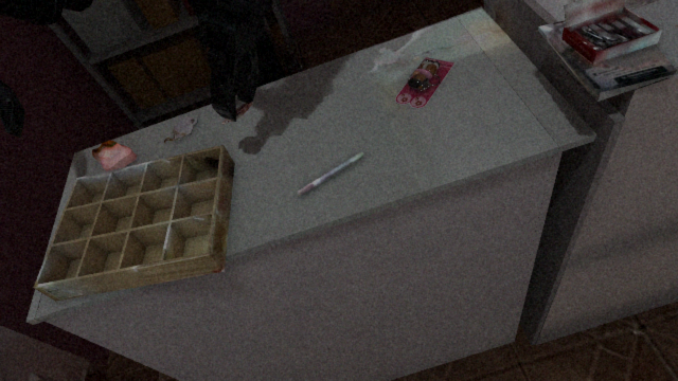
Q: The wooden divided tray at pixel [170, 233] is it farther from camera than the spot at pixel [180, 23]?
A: Nope
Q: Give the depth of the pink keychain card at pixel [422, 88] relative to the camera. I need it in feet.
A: 2.4 ft
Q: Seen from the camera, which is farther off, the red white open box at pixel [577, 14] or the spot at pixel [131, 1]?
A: The spot at pixel [131, 1]
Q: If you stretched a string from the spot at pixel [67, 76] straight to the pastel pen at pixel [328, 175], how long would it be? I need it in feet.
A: 6.6 ft
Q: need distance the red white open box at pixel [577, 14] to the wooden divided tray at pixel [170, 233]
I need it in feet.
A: 2.1 ft
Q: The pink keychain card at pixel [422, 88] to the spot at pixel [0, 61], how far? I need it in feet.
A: 5.9 ft
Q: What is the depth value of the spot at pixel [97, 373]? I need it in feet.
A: 5.4 ft
